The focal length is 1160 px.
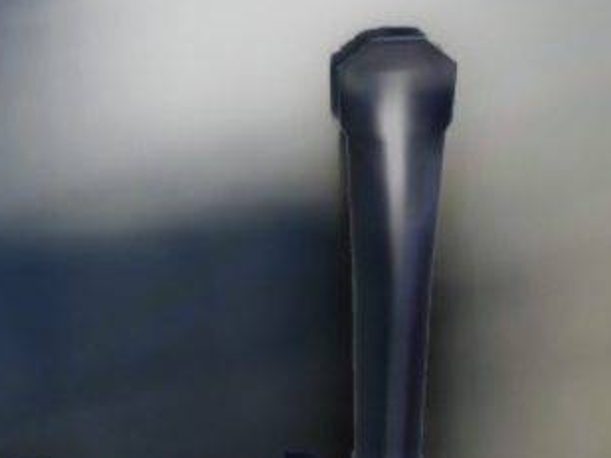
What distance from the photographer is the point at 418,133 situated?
0.111 metres

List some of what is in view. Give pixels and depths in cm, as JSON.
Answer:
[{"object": "thin brush", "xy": [394, 269], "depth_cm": 11.4}]

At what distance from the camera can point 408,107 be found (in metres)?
0.110

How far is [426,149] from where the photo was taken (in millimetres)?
111

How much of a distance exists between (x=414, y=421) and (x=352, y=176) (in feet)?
0.090

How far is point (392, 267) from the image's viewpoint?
0.375 ft

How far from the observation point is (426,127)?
111 mm

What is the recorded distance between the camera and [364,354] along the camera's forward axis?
0.391 ft

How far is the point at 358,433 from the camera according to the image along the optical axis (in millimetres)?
124

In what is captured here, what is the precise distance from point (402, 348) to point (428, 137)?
0.022 m

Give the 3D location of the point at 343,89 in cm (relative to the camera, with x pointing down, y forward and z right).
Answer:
(-1.3, 11.0, 0.3)

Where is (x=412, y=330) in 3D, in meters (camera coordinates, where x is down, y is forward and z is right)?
(0.010, 0.117, 0.011)

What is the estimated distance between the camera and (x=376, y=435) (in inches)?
4.79
